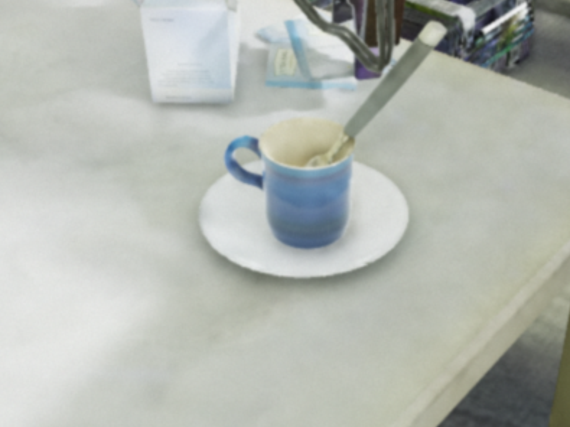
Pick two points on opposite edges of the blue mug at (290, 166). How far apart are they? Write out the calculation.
Physical size ≈ 8.4 cm
Edge pixels: (290, 118), (290, 246)
Size in pixels = 246 - 118 = 128 px
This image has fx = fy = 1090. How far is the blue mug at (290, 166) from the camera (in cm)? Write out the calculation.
Distance = focal length · physical size / size in pixels = 1090 · 8.4 / 128 = 71.5 cm
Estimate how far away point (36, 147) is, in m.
0.80
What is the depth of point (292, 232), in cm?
70.1
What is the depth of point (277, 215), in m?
0.70
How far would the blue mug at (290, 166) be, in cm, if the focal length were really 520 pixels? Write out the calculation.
Distance = focal length · physical size / size in pixels = 520 · 8.4 / 128 = 34.1 cm
